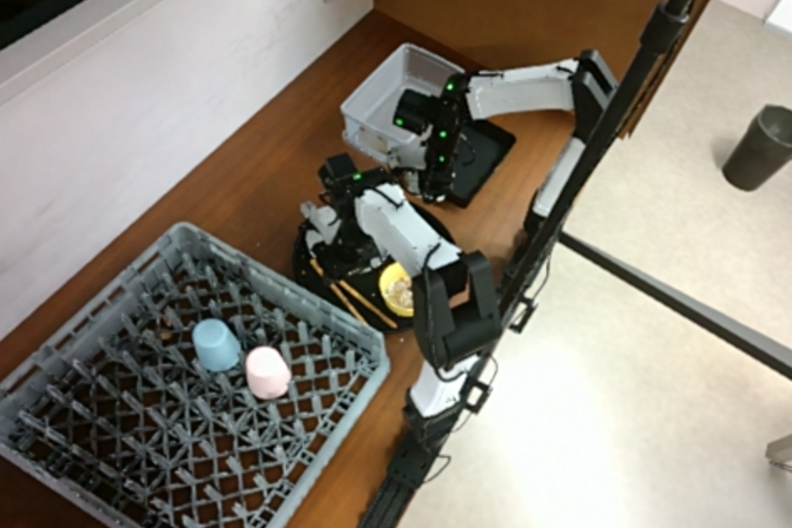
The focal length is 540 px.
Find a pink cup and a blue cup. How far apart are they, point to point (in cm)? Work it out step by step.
Pink cup: at (266, 360), depth ≈ 93.2 cm
Blue cup: at (213, 346), depth ≈ 93.3 cm
Gap across the image ≈ 9.6 cm
Depth gap = 93.3 - 93.2 = 0.1 cm
Distance = sqrt(gap across the image^2 + depth gap^2) = sqrt(9.6^2 + 0.1^2) = 9.6 cm
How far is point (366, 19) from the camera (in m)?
1.57
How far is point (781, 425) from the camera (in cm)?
200.6
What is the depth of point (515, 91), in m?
0.88
